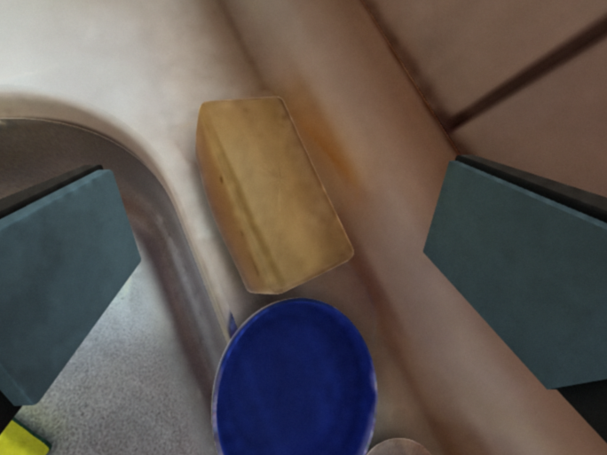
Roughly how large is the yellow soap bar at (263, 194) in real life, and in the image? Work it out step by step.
Physical size ≈ 9.1 cm
Endpoints: (220, 100), (305, 282)
Size in the image = √((305 - 220)² + (282 - 100)²) = 201 px
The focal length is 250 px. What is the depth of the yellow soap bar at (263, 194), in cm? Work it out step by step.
Depth = focal length × physical size / size in the image = 250 × 9.1 / 201 = 11.3 cm
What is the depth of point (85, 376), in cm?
21.0
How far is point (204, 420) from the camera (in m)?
0.222
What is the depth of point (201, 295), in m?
0.197
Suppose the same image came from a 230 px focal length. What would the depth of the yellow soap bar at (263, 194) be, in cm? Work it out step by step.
Depth = focal length × physical size / size in the image = 230 × 9.1 / 201 = 10.4 cm
